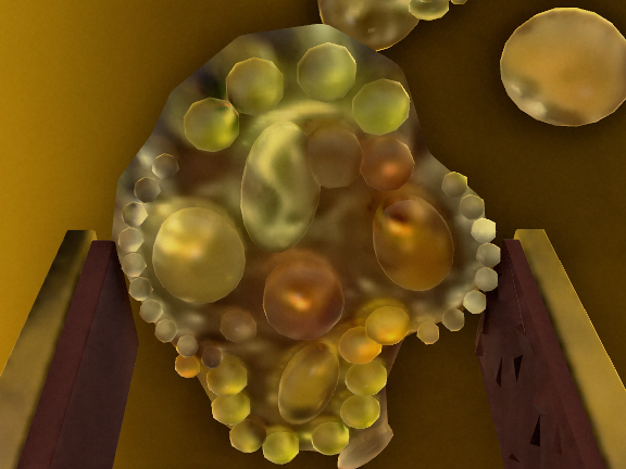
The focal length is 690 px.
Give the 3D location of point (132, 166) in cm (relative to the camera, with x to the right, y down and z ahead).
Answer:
(-2.2, -0.8, 8.2)

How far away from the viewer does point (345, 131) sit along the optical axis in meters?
0.077

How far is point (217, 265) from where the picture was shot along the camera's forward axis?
85 millimetres

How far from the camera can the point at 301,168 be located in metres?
0.078

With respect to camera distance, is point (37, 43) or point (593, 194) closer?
point (37, 43)

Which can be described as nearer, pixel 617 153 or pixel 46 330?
pixel 46 330

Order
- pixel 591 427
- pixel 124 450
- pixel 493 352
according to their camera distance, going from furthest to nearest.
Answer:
pixel 124 450 → pixel 493 352 → pixel 591 427

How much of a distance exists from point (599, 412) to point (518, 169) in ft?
0.167

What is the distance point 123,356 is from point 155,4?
4.7 centimetres

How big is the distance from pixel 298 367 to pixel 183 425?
0.031 meters

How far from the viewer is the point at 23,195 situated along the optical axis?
0.294 feet

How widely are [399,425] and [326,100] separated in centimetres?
7.5

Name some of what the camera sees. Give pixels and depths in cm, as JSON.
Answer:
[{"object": "beaded applique", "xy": [348, 252], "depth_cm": 8.9}, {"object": "translucent golden stone", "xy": [553, 80], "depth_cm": 9.8}]

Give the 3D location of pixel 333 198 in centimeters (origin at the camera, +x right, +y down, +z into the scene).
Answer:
(0.2, -0.4, 8.4)

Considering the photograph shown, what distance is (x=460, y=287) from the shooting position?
9.3 cm

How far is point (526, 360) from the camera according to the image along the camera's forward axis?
8.0 centimetres

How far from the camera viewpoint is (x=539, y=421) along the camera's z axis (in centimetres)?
7.7

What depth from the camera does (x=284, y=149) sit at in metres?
0.076
